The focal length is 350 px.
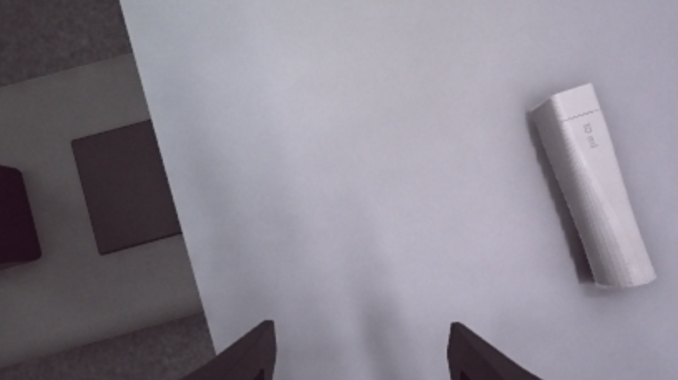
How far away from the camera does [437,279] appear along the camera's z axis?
0.528ft

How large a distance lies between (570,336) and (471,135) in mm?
106

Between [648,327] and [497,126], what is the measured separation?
11.9 cm

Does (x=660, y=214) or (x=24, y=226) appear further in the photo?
(x=24, y=226)

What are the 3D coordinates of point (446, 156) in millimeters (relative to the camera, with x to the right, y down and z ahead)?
(52, -15, 168)

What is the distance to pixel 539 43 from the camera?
0.568 feet

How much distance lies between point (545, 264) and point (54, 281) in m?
0.73

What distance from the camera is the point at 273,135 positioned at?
17.4 centimetres

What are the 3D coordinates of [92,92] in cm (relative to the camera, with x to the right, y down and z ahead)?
(-41.1, -15.9, 64.4)

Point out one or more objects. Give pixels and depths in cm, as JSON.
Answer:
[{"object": "white tube", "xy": [602, 186], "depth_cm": 14.2}]

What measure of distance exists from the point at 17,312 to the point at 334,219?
2.322ft

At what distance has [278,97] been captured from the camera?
17.6cm

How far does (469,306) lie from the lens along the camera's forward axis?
0.520ft

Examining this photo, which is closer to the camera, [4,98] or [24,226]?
[24,226]

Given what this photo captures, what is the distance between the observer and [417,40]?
176mm

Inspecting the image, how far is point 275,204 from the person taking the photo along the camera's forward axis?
0.17 m

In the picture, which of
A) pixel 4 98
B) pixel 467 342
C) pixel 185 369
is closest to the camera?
pixel 467 342

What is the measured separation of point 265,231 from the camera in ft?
0.55
